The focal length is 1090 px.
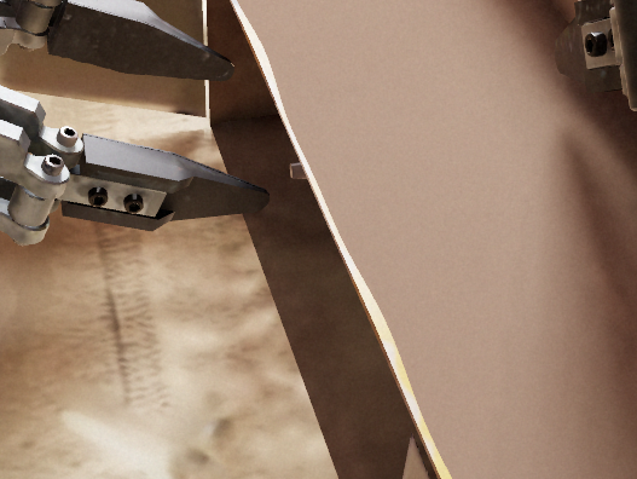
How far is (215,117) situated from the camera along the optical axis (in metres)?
0.436

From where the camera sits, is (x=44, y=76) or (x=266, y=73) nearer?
(x=266, y=73)

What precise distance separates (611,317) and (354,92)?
10.3 cm

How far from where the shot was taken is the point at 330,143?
0.296 metres

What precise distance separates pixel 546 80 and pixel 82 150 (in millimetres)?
123

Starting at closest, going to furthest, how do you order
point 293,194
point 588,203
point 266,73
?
point 588,203
point 266,73
point 293,194

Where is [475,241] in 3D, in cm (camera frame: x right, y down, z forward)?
(3.8, 0.0, 26.1)

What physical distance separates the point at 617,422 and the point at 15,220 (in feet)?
0.512

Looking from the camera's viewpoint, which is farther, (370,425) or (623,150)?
(370,425)

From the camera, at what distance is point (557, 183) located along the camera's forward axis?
263mm

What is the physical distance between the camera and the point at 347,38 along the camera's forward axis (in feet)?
1.043

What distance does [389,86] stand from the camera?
0.301m

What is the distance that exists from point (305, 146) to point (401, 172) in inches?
1.23

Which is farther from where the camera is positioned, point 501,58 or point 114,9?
point 114,9

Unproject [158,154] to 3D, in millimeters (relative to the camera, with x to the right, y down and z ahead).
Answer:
(-44, -24, 303)

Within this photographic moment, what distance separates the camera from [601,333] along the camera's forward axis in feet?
0.774

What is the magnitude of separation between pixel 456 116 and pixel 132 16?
120mm

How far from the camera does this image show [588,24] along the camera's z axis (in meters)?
0.232

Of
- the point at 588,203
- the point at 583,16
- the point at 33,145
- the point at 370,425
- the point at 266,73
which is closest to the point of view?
the point at 583,16

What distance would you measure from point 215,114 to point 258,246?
0.069 metres

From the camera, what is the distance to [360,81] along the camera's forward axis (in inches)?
12.03

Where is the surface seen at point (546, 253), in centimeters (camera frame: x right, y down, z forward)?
(5.3, 0.3, 25.2)

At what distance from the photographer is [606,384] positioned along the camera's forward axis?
229mm
